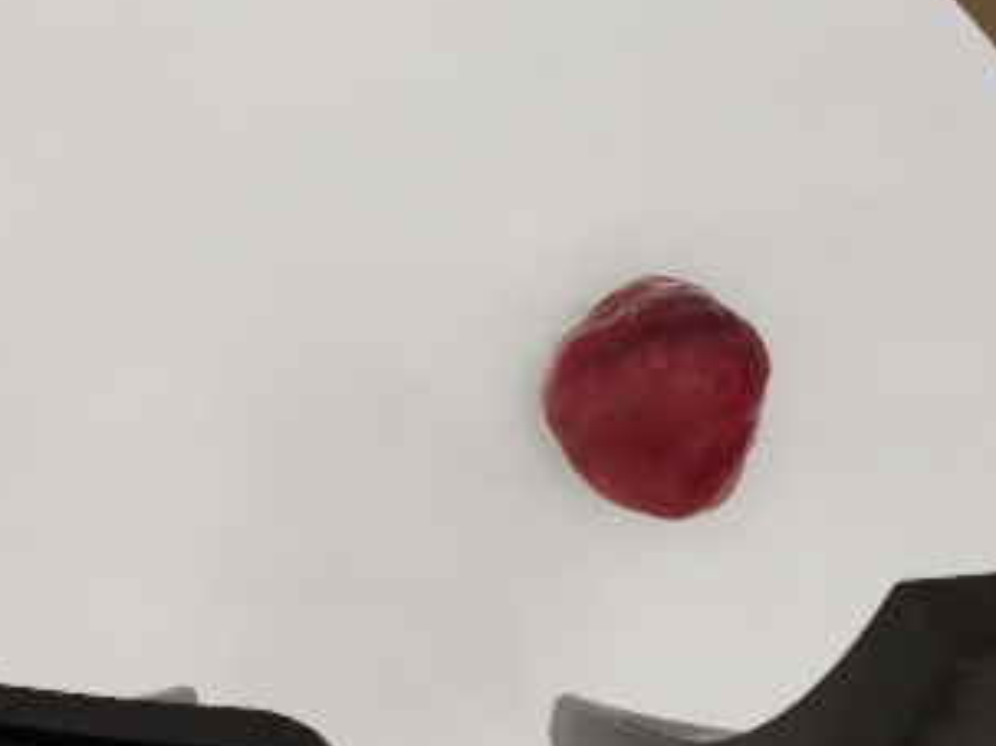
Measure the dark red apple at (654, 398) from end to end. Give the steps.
True span: about 7.2 cm
Edge pixels: (604, 499), (707, 292)
Apparent span = sqrt((707 - 604)^2 + (499 - 292)^2) = 231 px
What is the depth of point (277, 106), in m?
0.357
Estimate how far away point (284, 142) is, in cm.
35.2
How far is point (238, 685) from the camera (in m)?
0.314
